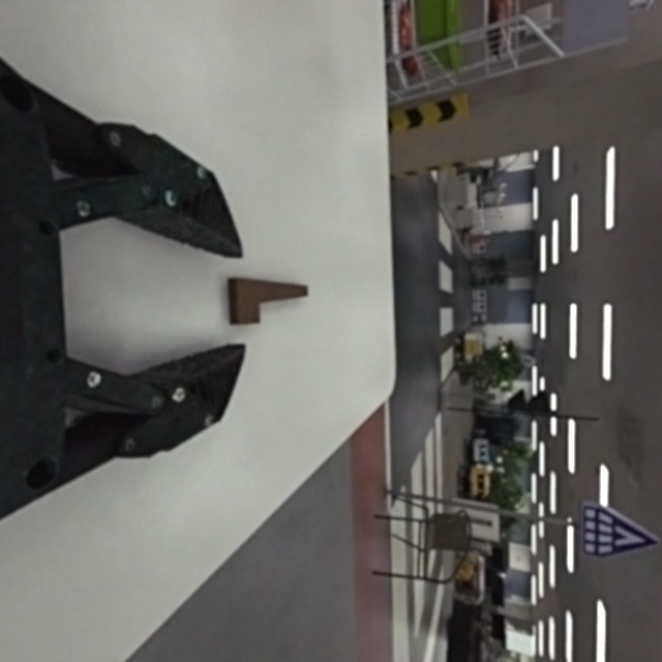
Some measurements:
Is pixel (323, 433) within 2 in of the gripper's line of approach? (Y/N) N
Test item: indicate whether pixel (378, 347) is located left or right of the gripper. Reply in plain English. Confirmed: right.
how far ahead along the gripper direction is pixel (323, 433)
Report lengths in inches. Reply in plain English. About 4.1 in, forward only.
Is it an upward or downward move in the gripper's image to point at pixel (378, 347)? Reply in plain English. Shift down.
How should I move, left or right, to get my gripper in line with pixel (313, 270)? Reply in plain English. Right for pixel (313, 270).
How far in front of the end effector tip, along its axis, is pixel (378, 347)? Report lengths in inches. Reply in plain English. Pixel (378, 347) is 10.2 in ahead.
In the camera's picture, would you move the gripper up or down to point at pixel (313, 270)? Reply in plain English. Up, in the image.
